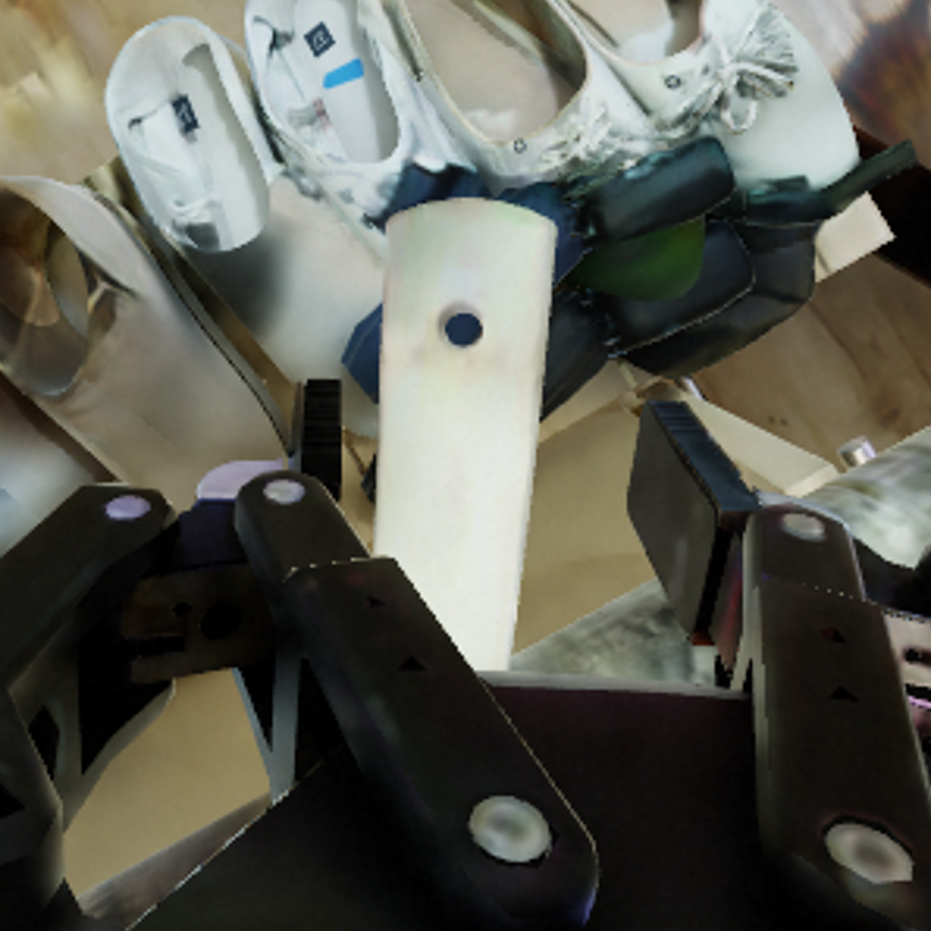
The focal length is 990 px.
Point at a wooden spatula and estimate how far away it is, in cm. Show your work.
Pixel: (481, 474)
Opposite edges: (379, 425), (535, 439)
Size in the image = sqrt((535 - 379)^2 + (439 - 425)^2) = 157 px
True size: about 2.5 cm
Distance = focal length * true size / size in the image = 990 * 2.5 / 157 = 15.8 cm
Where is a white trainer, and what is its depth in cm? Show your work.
Pixel: (380, 123)
Opposite edges: (282, 139), (400, 67)
Size in the image = sqrt((400 - 282)^2 + (139 - 67)^2) = 138 px
True size: about 7.3 cm
Distance = focal length * true size / size in the image = 990 * 7.3 / 138 = 52.4 cm
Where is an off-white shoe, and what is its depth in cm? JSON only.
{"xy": [788, 136], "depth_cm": 49.1}
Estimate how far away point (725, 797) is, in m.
0.08
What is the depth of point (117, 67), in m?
0.54
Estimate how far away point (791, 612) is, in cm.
9.7
